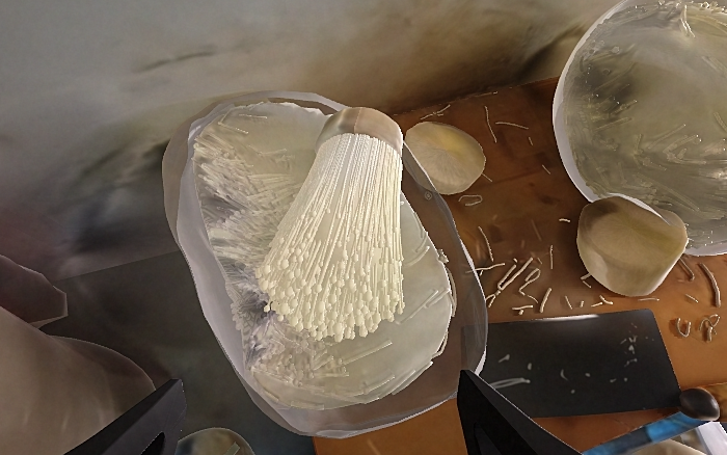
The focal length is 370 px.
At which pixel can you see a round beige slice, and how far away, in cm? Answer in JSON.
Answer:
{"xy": [613, 239], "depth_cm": 35.2}

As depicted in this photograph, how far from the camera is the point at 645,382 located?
33.8 cm

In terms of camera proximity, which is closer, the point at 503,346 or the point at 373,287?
the point at 373,287

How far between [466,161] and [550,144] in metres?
0.119

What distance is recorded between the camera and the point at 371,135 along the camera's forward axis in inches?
10.18

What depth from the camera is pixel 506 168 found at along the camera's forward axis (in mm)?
418

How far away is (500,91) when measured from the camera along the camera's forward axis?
0.460 m

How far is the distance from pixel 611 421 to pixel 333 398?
0.768 feet

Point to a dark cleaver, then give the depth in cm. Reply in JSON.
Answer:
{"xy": [553, 372], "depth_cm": 33.7}

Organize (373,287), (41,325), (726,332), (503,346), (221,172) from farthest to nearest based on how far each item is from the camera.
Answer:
(41,325) → (726,332) → (503,346) → (221,172) → (373,287)

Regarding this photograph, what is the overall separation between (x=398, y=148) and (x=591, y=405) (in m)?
0.264

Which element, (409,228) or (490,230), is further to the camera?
(490,230)

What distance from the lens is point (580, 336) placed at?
35.0cm

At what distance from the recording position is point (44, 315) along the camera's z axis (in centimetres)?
49.6

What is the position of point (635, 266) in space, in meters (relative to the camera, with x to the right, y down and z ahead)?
(0.225, 0.030, 0.334)

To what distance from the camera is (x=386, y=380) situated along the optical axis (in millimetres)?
264

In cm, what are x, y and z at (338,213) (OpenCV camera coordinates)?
(-1.6, -0.9, 21.5)

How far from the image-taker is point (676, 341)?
35.9 cm

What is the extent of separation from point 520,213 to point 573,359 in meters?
0.141
